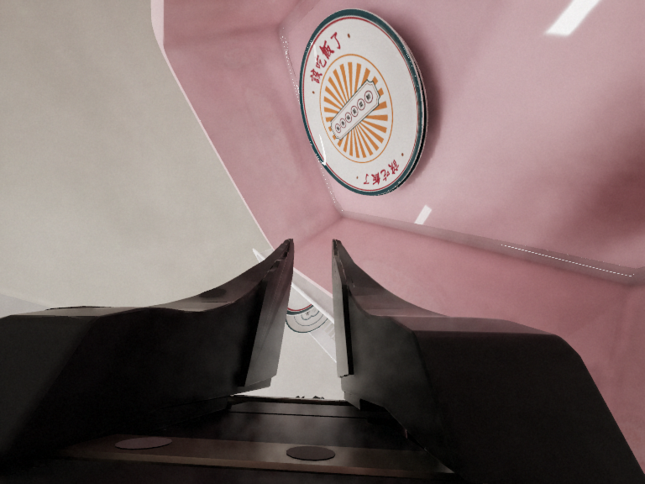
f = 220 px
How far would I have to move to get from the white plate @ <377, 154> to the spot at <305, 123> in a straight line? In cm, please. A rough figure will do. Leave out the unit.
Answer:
12
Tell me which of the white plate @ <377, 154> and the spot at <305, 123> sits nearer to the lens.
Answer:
white plate @ <377, 154>
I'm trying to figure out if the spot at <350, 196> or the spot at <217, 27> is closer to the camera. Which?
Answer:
spot at <217, 27>
